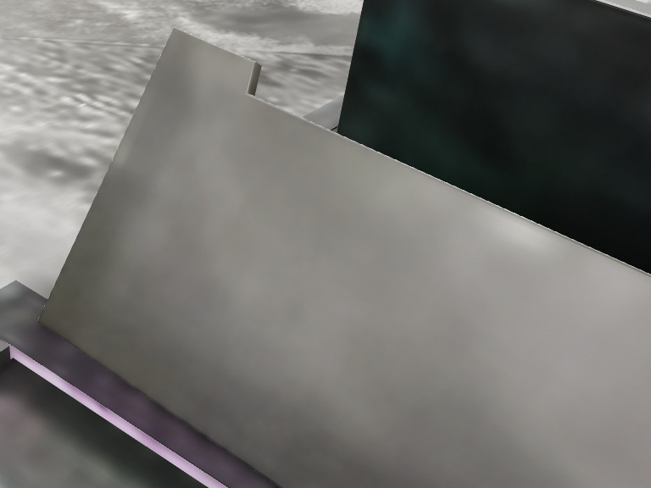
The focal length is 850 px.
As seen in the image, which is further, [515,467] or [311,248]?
[311,248]

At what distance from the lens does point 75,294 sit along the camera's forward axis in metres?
0.226

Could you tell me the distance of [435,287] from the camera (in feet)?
0.619

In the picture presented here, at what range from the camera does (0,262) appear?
25.1cm

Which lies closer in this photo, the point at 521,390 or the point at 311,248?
the point at 521,390

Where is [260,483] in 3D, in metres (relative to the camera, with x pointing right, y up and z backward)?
(-0.015, -0.056, -0.198)

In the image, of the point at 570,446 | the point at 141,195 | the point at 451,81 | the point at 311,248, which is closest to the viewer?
the point at 570,446

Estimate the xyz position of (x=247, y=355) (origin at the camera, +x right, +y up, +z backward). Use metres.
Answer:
(-0.019, -0.027, -0.205)

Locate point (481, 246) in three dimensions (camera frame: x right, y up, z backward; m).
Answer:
(0.034, 0.000, -0.186)

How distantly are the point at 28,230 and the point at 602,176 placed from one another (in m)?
0.189

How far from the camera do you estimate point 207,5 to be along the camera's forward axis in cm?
44.9

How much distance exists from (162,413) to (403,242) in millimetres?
74

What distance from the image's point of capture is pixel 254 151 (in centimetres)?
21.1

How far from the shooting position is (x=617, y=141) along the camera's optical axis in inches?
11.16

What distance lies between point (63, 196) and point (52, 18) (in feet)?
0.521

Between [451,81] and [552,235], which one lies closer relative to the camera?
[552,235]

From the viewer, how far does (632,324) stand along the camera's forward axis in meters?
0.172

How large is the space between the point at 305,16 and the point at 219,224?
0.889 feet

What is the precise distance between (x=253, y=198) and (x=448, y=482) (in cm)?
8.1

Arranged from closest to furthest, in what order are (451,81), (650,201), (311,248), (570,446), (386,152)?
(570,446)
(311,248)
(650,201)
(451,81)
(386,152)

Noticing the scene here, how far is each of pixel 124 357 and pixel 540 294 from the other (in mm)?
105

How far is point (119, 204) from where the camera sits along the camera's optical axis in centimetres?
22.5

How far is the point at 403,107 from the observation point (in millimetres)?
323
